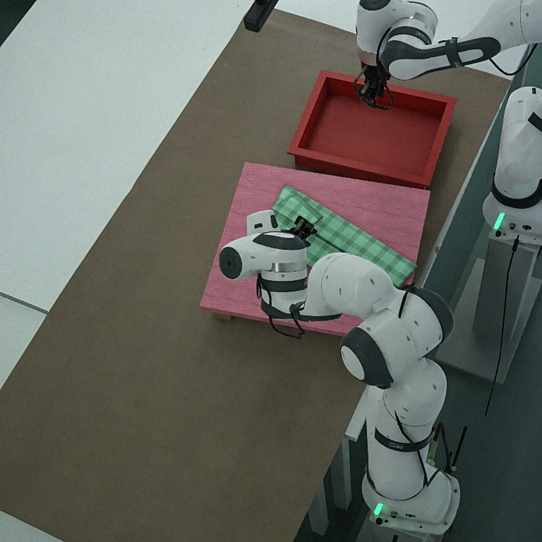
Is the camera more than 4 meters away from pixel (x=138, y=348)?
(A) Yes
(B) No
B

Taking depth into account, what's the distance between pixel (x=433, y=232) and pixel (x=408, y=295)?
(A) 0.47 meters
(B) 0.78 meters
B

Which one is closer up, pixel (x=408, y=295) or pixel (x=285, y=402)?
(A) pixel (x=285, y=402)
(B) pixel (x=408, y=295)
B

What's the camera depth reading for pixel (x=24, y=509)?
(A) 2.27 meters
(B) 4.52 meters
A

How far away does pixel (x=433, y=232) sit from the point where this was shot?
(A) 0.92 meters
(B) 2.53 meters
(C) 1.53 meters
(D) 0.56 meters
B

